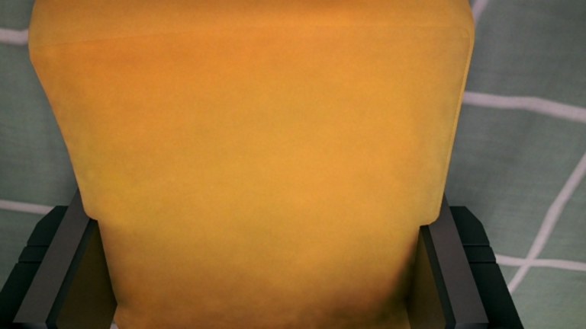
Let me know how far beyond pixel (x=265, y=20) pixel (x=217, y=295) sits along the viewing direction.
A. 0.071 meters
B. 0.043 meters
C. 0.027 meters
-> C.
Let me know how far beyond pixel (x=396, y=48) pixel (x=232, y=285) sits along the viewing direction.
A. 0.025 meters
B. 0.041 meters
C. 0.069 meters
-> A.
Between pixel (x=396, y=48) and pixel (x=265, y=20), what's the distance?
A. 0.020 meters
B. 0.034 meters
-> A.
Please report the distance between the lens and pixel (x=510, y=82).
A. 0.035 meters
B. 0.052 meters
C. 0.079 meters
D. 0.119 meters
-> D.
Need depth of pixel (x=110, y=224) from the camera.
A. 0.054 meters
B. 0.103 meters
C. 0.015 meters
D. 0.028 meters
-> B.
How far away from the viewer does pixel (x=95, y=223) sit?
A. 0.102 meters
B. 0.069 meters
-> A.
